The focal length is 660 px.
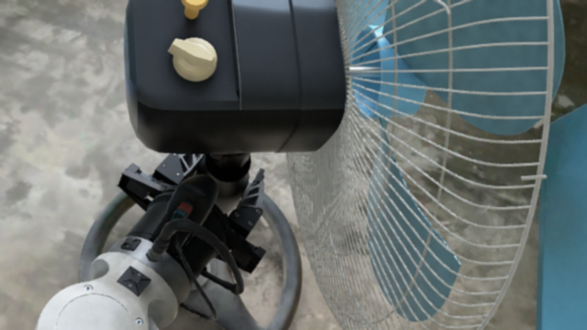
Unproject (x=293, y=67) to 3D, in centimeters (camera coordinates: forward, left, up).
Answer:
(44.8, 0.0, 6.6)

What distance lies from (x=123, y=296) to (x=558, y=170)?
1.338 m

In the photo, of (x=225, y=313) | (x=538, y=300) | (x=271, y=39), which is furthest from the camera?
(x=538, y=300)

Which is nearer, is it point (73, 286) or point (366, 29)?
point (73, 286)

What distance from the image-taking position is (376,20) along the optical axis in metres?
0.558

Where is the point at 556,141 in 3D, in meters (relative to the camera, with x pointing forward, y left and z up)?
(1.621, -0.643, 0.057)

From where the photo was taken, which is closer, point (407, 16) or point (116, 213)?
point (407, 16)

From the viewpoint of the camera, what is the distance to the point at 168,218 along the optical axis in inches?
20.88

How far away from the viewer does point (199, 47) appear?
42.4 centimetres

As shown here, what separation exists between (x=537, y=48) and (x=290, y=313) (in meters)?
1.024

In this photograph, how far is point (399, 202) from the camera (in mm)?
507

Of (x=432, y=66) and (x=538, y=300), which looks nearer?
(x=432, y=66)

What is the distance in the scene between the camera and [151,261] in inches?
20.41

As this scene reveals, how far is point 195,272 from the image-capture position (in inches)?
21.89

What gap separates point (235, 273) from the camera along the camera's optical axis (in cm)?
52.1

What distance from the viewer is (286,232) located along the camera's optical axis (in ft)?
4.424

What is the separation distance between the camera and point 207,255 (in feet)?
1.869

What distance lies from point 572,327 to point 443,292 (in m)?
1.090

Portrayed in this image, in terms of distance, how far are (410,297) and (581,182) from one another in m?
1.214

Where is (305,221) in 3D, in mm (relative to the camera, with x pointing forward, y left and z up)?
(602, -11, -51)

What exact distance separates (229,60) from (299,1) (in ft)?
0.220

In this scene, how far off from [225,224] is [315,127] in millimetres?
157

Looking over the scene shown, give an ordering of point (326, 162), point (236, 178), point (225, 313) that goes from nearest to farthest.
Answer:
1. point (326, 162)
2. point (236, 178)
3. point (225, 313)
